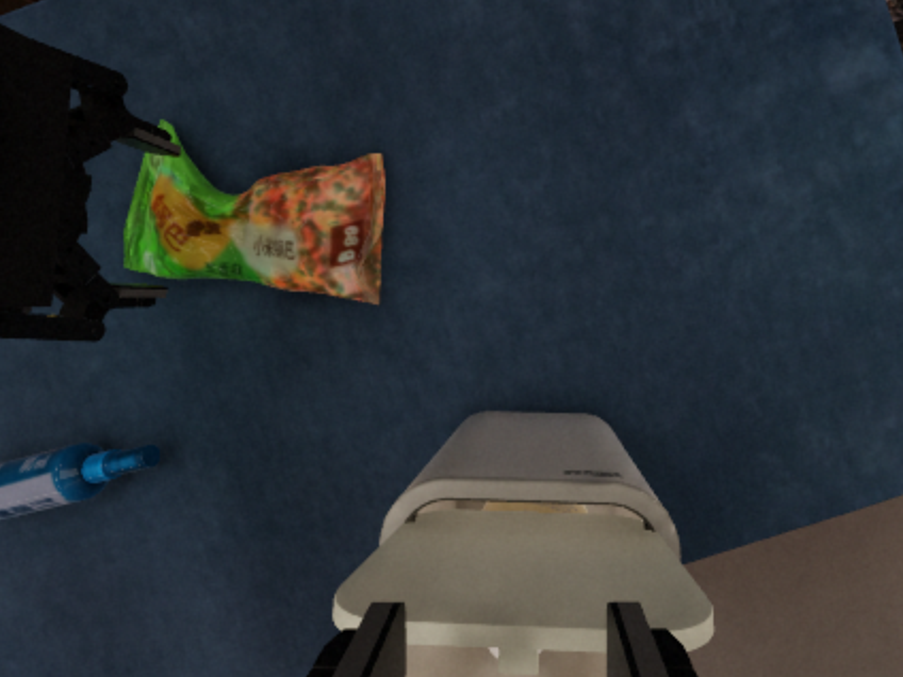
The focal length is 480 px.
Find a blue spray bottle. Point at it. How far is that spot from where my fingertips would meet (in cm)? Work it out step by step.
Where the fingertips would meet: at (505, 654), depth ~ 10.5 cm
Blue spray bottle: at (41, 473), depth ~ 36.3 cm
Forward = object depth - fingertip depth = 36.3 - 10.5 = 25.8 cm
Right of the fingertips ~ -35.9 cm
Down from the fingertips ~ 4.6 cm
Total distance = sqrt(forward**2 + right**2 + down**2) = sqrt(25.8**2 + (-35.9)**2 + 4.6**2) = 44.4 cm
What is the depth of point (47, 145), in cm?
17.0
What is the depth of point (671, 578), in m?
0.171
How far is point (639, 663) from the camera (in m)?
0.089
